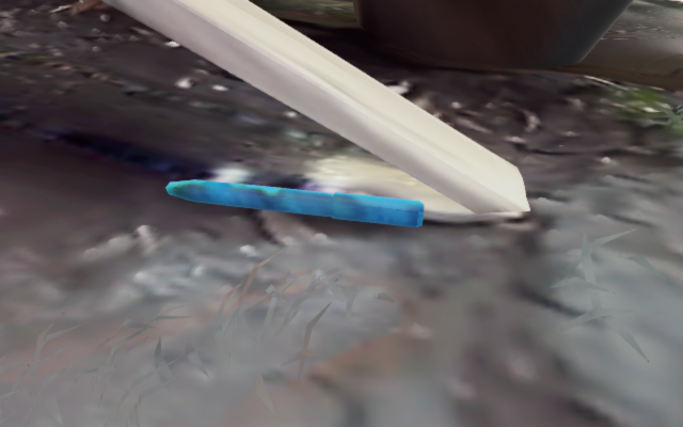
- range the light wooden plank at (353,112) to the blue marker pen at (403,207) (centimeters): 4.8
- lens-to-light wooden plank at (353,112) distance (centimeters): 19.8
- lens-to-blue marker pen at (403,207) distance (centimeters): 20.7
